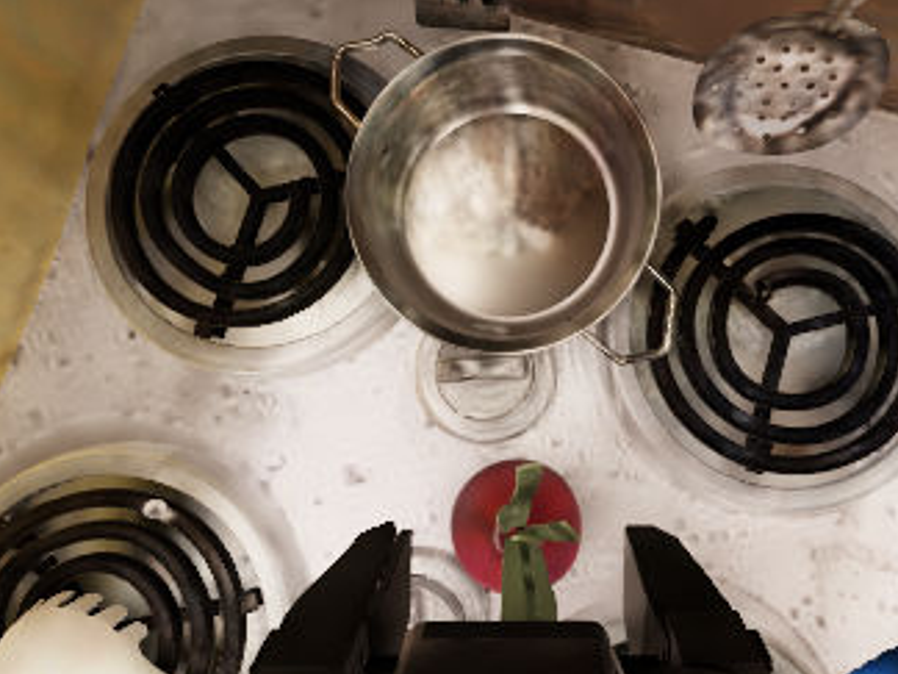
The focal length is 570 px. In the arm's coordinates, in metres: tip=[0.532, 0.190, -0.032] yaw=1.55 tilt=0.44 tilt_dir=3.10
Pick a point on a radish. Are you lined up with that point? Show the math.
Radish: at (494, 539)
Spot straight below the gripper: (518, 535)
Error right in the image: about -0.008 m
Error up in the image: about -0.004 m
Image right, in the arm's axes = (cos(yaw), sin(yaw)) = (cos(1.55), sin(1.55)) = (0.021, 1.000)
Image up, in the arm's axes = (-sin(yaw), cos(yaw)) = (-1.000, 0.021)
Move = error right * image right + error up * image up = -0.008 * (0.021, 1.000) + (-0.004) * (-1.000, 0.021) = (0.004, -0.008) m
Target = tip + move = (0.532, 0.190) + (0.004, -0.008) = (0.536, 0.182) m
Length of the move = sqrt(0.004^2 + (-0.008)^2) = 0.009 m
Lined up (within 0.02 m)? 0.009 < 0.02, so yes
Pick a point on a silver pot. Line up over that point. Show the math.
Silver pot: at (525, 170)
Spot straight below the gripper: (518, 535)
Error right in the image: about 0.002 m
Error up in the image: about 0.126 m
Image right, in the arm's axes = (cos(yaw), sin(yaw)) = (cos(1.55), sin(1.55)) = (0.021, 1.000)
Image up, in the arm's axes = (-sin(yaw), cos(yaw)) = (-1.000, 0.021)
Move = error right * image right + error up * image up = 0.002 * (0.021, 1.000) + 0.126 * (-1.000, 0.021) = (-0.126, 0.005) m
Target = tip + move = (0.532, 0.190) + (-0.126, 0.005) = (0.406, 0.195) m
Length of the move = sqrt((-0.126)^2 + 0.005^2) = 0.126 m
Already lined up (within 0.02 m)? 0.126 >= 0.02, so no
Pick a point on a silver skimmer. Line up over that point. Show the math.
Silver skimmer: at (785, 34)
Spot straight below the gripper: (518, 535)
Error right in the image: about 0.065 m
Error up in the image: about 0.127 m
Image right, in the arm's axes = (cos(yaw), sin(yaw)) = (cos(1.55), sin(1.55)) = (0.021, 1.000)
Image up, in the arm's axes = (-sin(yaw), cos(yaw)) = (-1.000, 0.021)
Move = error right * image right + error up * image up = 0.065 * (0.021, 1.000) + 0.127 * (-1.000, 0.021) = (-0.126, 0.068) m
Target = tip + move = (0.532, 0.190) + (-0.126, 0.068) = (0.406, 0.258) m
Length of the move = sqrt((-0.126)^2 + 0.068^2) = 0.143 m
Already lined up (within 0.02 m)? 0.143 >= 0.02, so no
